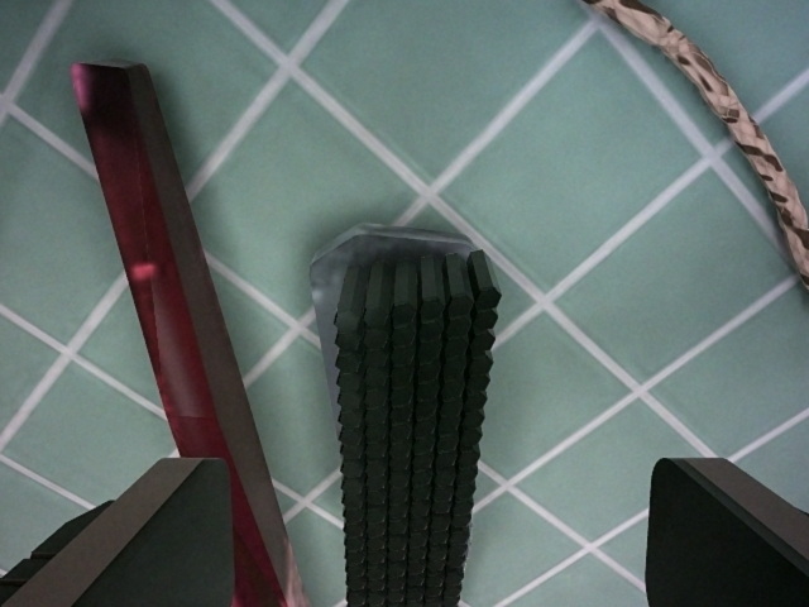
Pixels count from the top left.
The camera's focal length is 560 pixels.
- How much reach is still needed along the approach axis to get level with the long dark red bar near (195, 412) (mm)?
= 60
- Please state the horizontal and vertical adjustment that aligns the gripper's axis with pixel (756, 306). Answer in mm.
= 81 to the right, 18 up
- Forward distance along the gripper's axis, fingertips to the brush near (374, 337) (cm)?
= 4.0
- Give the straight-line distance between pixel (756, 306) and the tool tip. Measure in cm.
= 11.0
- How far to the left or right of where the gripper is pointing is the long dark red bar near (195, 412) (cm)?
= 5.2 to the left
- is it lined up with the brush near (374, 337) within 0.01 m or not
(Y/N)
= N
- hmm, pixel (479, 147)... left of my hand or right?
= right
